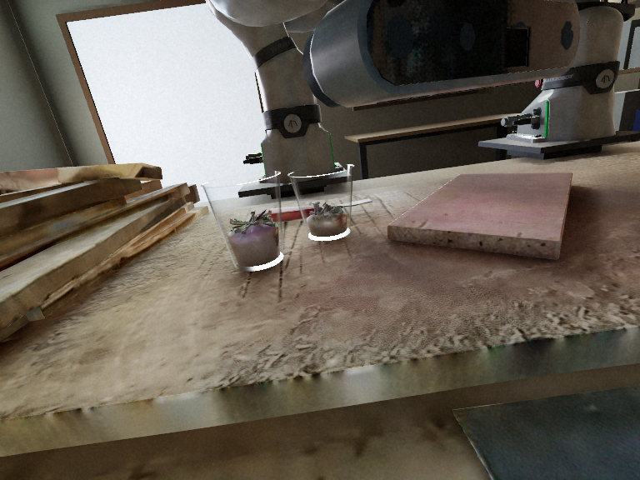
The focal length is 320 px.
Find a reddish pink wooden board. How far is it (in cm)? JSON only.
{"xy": [536, 209], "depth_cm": 29.9}
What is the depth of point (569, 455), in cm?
13.2
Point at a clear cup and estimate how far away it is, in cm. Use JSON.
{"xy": [258, 215], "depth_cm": 27.0}
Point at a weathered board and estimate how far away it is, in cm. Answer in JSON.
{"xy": [88, 248], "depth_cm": 29.0}
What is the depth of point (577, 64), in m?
0.628
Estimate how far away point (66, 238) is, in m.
0.327
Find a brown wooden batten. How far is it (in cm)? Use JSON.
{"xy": [41, 244], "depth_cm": 30.6}
